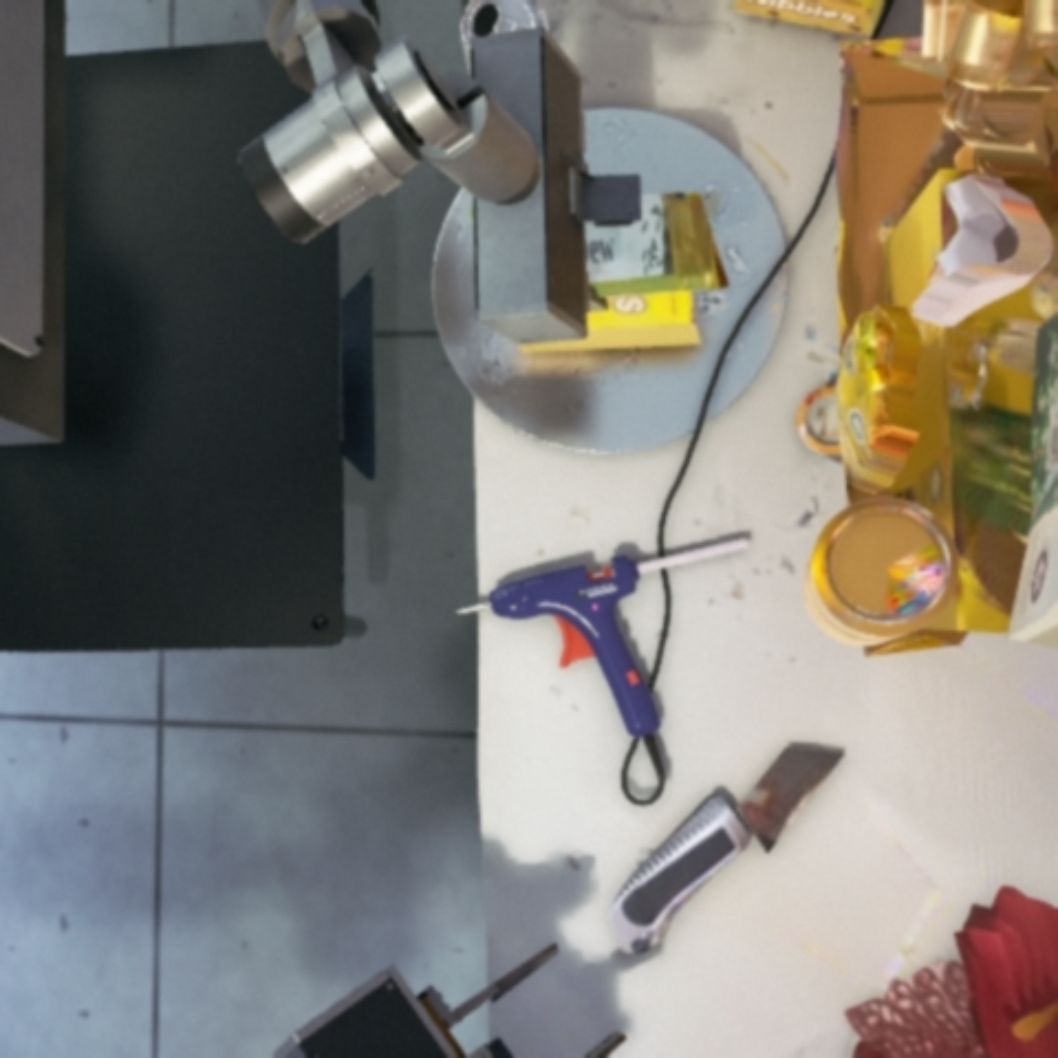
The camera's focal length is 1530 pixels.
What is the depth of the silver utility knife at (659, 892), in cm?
103.8
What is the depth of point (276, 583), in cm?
122.2
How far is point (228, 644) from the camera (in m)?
1.224
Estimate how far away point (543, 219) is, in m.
0.832
